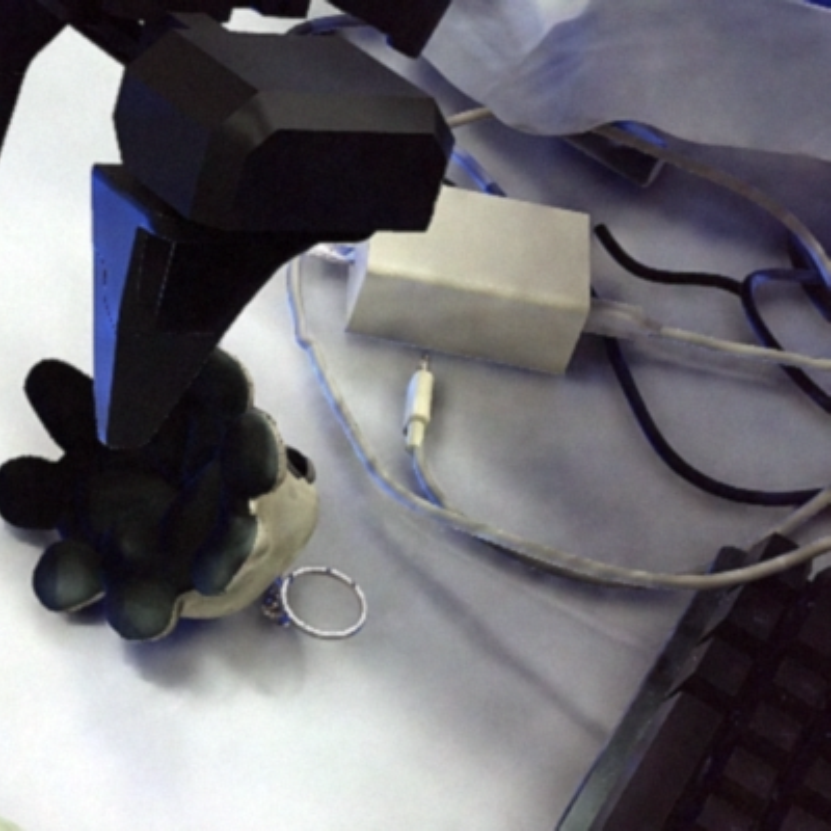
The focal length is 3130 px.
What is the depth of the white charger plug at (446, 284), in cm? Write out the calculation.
Physical size ≈ 5.0 cm
Endpoints: (434, 350), (465, 189)
Size in the image = √((465 - 434)² + (350 - 189)²) = 164 px
Distance from the camera = focal length × physical size / size in the image = 3130 × 5.0 / 164 = 95.4 cm
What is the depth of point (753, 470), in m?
0.93
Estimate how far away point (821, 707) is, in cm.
84.2
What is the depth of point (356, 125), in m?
0.62
